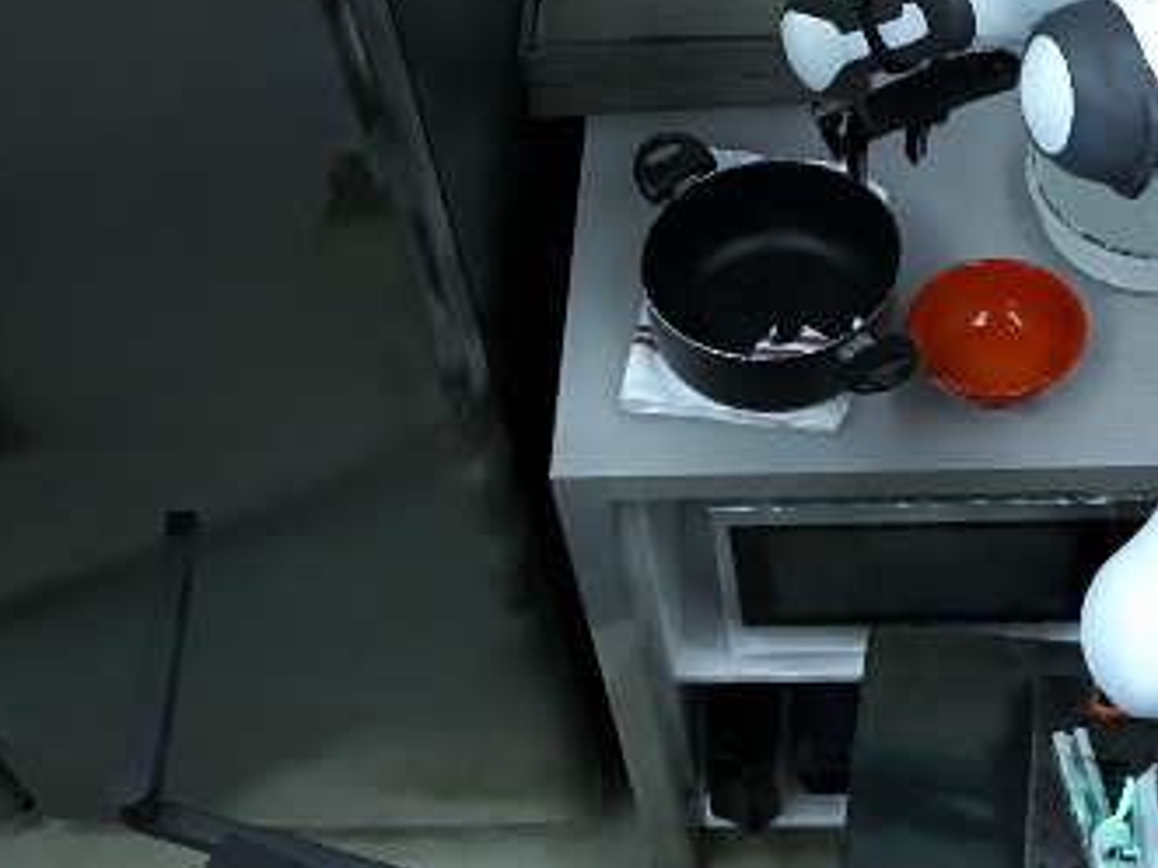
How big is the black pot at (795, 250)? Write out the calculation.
Real size ~ 24.9 cm
Opposite edges: (640, 278), (902, 261)
Size in the image = sqrt((902 - 640)**2 + (278 - 261)**2) = 263 px
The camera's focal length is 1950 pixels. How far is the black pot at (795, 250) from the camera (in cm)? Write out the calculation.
Distance from the camera = focal length * real size / size in the image = 1950 * 24.9 / 263 = 184.6 cm
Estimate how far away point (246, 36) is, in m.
1.463
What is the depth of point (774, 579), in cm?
202.3
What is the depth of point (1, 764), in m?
2.557
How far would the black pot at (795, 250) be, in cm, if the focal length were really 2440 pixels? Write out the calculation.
Distance from the camera = focal length * real size / size in the image = 2440 * 24.9 / 263 = 231.0 cm
